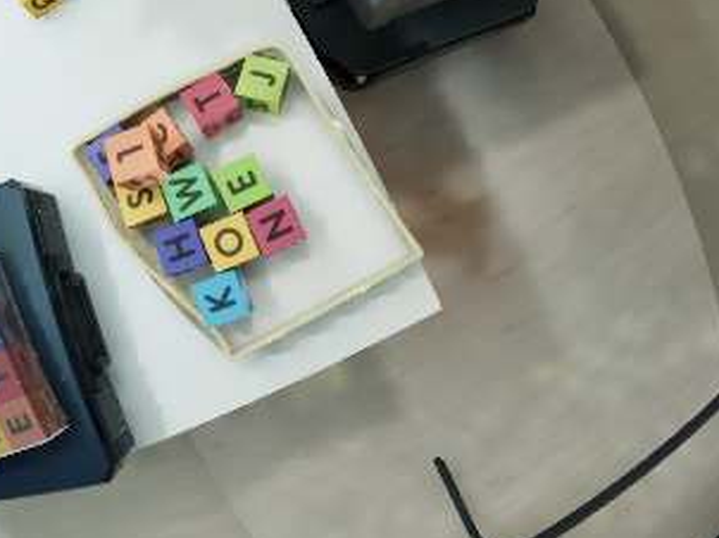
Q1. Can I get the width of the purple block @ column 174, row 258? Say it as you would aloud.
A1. five centimetres

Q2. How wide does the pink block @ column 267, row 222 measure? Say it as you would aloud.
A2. five centimetres

